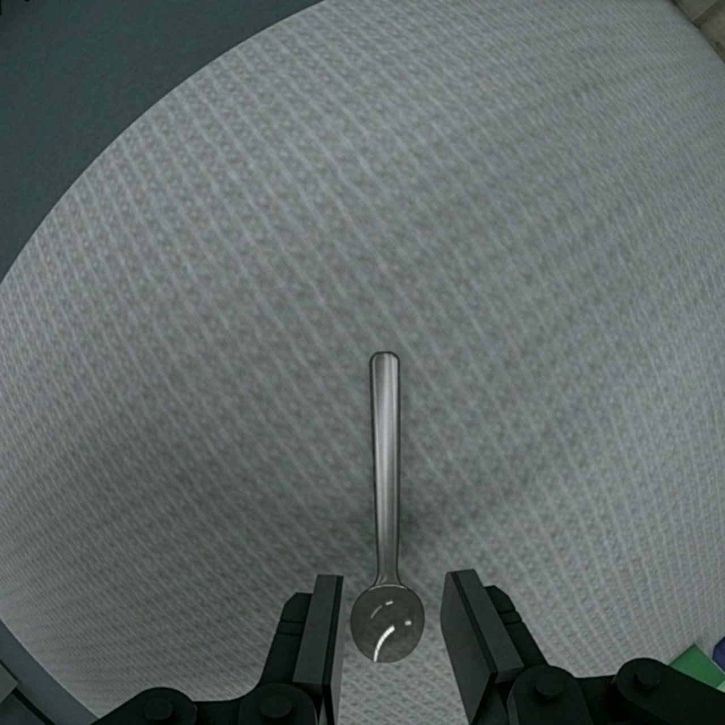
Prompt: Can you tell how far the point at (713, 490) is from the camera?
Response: Seen from the camera, the point at (713, 490) lies at a depth of 125 millimeters.

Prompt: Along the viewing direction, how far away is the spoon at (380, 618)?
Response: The depth of the spoon at (380, 618) is 127 millimeters.

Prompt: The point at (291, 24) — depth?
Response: The distance from the camera to the point at (291, 24) is 109 millimeters.

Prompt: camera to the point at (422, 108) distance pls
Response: The point at (422, 108) sits 113 millimeters from the camera.

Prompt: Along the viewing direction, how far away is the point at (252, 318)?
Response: The distance from the camera to the point at (252, 318) is 119 millimeters.

